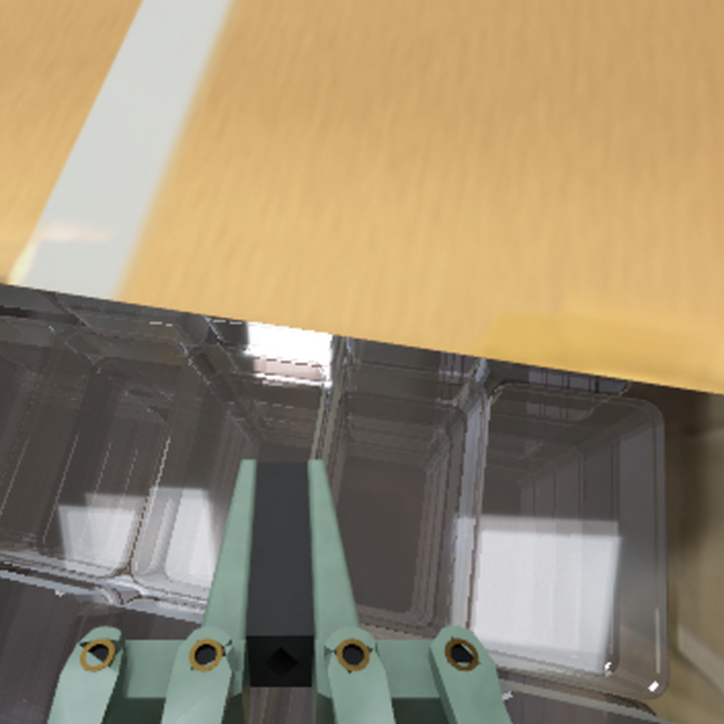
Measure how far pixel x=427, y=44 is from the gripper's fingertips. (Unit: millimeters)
213 mm

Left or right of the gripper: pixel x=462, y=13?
right

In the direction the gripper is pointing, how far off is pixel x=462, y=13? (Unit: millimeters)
191 mm

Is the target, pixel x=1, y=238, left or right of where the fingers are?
left

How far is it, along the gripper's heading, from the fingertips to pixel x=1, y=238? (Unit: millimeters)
114 mm

